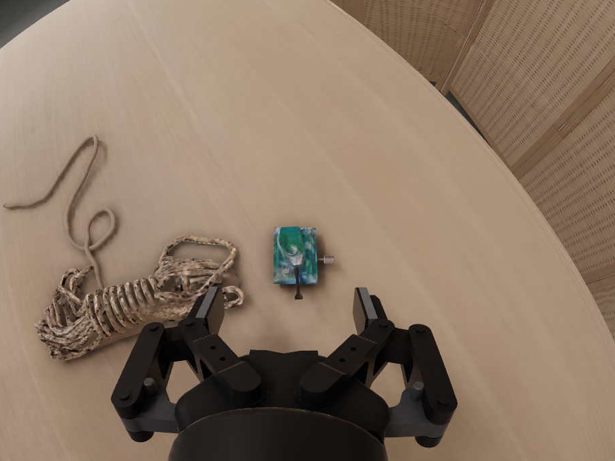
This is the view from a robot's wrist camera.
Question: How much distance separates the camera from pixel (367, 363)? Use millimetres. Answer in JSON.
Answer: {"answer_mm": 137}

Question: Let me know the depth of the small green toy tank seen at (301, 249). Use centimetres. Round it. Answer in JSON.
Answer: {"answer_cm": 25}

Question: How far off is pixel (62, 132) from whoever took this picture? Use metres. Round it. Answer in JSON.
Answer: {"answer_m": 0.32}

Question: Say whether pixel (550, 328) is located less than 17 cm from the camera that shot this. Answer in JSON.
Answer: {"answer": false}

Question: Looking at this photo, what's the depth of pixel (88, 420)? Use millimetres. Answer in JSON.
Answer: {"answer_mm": 216}

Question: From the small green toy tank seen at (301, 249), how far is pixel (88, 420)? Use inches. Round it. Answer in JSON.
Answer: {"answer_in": 10}

